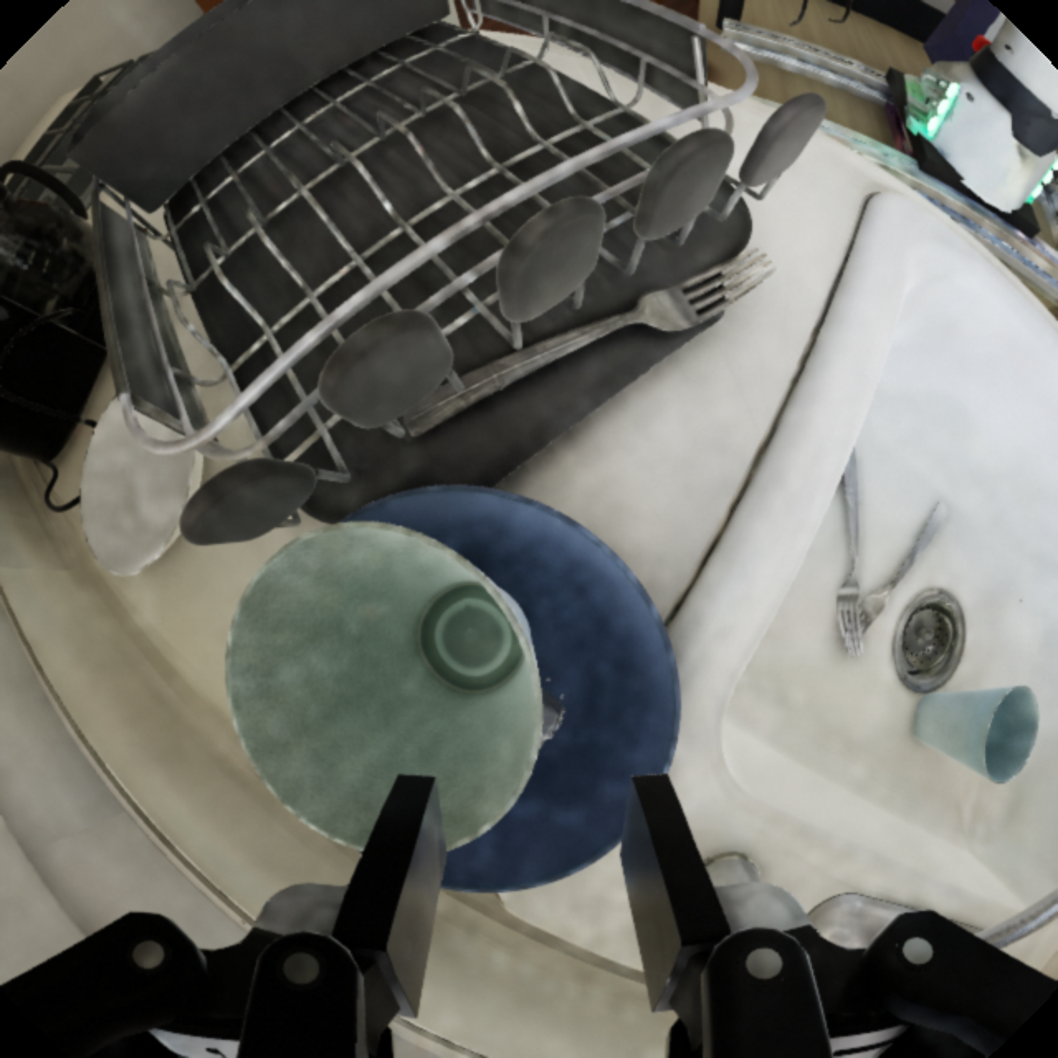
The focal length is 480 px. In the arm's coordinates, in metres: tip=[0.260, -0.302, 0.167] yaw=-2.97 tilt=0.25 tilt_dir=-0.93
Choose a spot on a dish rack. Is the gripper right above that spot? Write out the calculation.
Dish rack: at (389, 347)
Spot straight below the gripper: (565, 665)
Gap right in the picture ≈ -0.038 m
Gap up in the picture ≈ 0.101 m
Picture right, in the arm's axes = (cos(yaw), sin(yaw)) = (cos(-2.97), sin(-2.97)) = (-0.985, -0.171)
Picture up, in the arm's axes = (-sin(yaw), cos(yaw)) = (0.171, -0.985)
Move = gap right × picture right + gap up × picture up = -0.038 × (-0.985, -0.171) + 0.101 × (0.171, -0.985) = (0.055, -0.093) m
Target = tip + move = (0.260, -0.302) + (0.055, -0.093) = (0.315, -0.395) m
Distance to move = √(0.055² + (-0.093)²) = 0.108 m
Lined up (within 0.02 m)? 0.108 ≥ 0.02, so no
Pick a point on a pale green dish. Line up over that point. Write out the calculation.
Pale green dish: at (313, 681)
Spot straight below the gripper: (565, 665)
Gap right in the picture ≈ -0.081 m
Gap up in the picture ≈ 0.007 m (measured in the arm's xy plane; from this camera angle, the point appears below the landing spot)
Picture right, in the arm's axes = (cos(yaw), sin(yaw)) = (cos(-2.97), sin(-2.97)) = (-0.985, -0.171)
Picture up, in the arm's axes = (-sin(yaw), cos(yaw)) = (0.171, -0.985)
Move = gap right × picture right + gap up × picture up = -0.081 × (-0.985, -0.171) + 0.007 × (0.171, -0.985) = (0.081, 0.007) m
Target = tip + move = (0.260, -0.302) + (0.081, 0.007) = (0.341, -0.295) m
Distance to move = √(0.081² + 0.007²) = 0.081 m
Already lined up (within 0.02 m)? 0.081 ≥ 0.02, so no
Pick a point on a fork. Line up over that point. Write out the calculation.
Fork: at (673, 313)
Spot straight below the gripper: (565, 665)
Gap right in the picture ≈ 0.057 m
Gap up in the picture ≈ 0.172 m
Picture right, in the arm's axes = (cos(yaw), sin(yaw)) = (cos(-2.97), sin(-2.97)) = (-0.985, -0.171)
Picture up, in the arm's axes = (-sin(yaw), cos(yaw)) = (0.171, -0.985)
Move = gap right × picture right + gap up × picture up = 0.057 × (-0.985, -0.171) + 0.172 × (0.171, -0.985) = (-0.027, -0.179) m
Target = tip + move = (0.260, -0.302) + (-0.027, -0.179) = (0.233, -0.481) m
Distance to move = √((-0.027)² + (-0.179)²) = 0.181 m
Already lined up (within 0.02 m)? 0.181 ≥ 0.02, so no
